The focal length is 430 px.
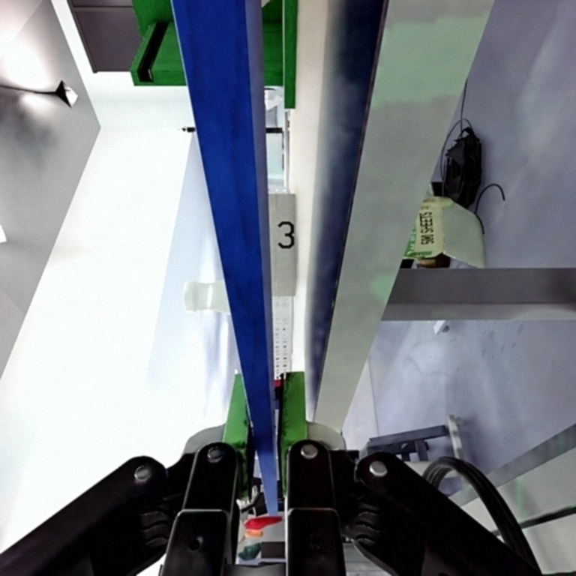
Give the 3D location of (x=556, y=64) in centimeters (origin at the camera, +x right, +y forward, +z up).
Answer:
(89.0, 141.6, 74.1)

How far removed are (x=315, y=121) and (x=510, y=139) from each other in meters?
1.809

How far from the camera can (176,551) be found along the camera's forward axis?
8.8 cm

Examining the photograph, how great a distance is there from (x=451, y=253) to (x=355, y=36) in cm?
202.0

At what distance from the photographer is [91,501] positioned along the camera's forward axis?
0.340ft

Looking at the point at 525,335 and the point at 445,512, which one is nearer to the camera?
the point at 445,512

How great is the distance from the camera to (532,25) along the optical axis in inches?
61.15

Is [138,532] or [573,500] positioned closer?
[138,532]

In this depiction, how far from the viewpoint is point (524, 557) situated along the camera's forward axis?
0.854 feet

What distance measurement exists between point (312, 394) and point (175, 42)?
47.4cm

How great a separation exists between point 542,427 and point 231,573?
173.6cm

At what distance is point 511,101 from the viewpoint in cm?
169.2

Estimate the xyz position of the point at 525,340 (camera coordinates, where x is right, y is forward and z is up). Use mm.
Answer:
(893, 1610, -196)

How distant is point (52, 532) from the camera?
9.6 cm

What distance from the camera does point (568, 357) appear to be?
136.7 cm

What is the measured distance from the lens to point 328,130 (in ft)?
0.487

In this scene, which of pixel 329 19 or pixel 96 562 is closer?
pixel 96 562
